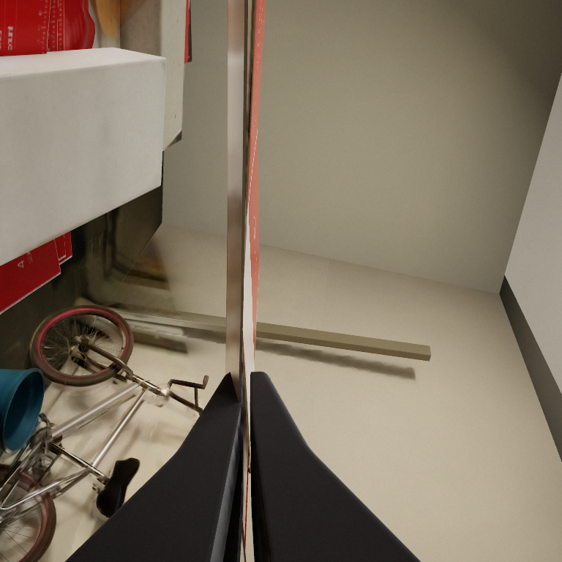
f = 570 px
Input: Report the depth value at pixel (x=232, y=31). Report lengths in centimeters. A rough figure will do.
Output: 8 centimeters.
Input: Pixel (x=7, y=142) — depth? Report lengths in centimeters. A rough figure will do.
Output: 35 centimeters.
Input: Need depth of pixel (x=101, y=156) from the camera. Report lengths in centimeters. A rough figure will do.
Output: 45 centimeters.
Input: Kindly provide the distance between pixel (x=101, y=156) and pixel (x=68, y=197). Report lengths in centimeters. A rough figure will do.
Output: 5 centimeters.
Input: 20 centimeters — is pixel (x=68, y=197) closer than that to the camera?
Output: No.
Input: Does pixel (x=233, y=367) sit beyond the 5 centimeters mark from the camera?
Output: Yes.
